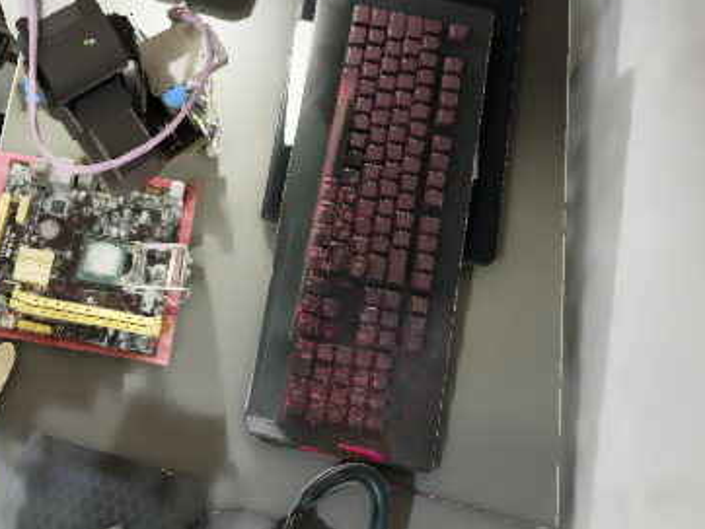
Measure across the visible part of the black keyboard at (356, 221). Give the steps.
Actual span ~ 18.6 cm
Edges: (280, 208), (463, 240)
Apparent span = sqrt((463 - 280)**2 + (240 - 208)**2) = 186 px
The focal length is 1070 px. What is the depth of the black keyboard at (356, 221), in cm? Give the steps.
Distance = focal length * actual span / apparent span = 1070 * 18.6 / 186 = 107.0 cm
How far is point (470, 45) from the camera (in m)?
1.13
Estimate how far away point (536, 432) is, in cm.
105.9
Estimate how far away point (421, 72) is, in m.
1.11
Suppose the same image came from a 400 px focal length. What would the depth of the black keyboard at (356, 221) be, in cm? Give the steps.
Distance = focal length * actual span / apparent span = 400 * 18.6 / 186 = 40.0 cm
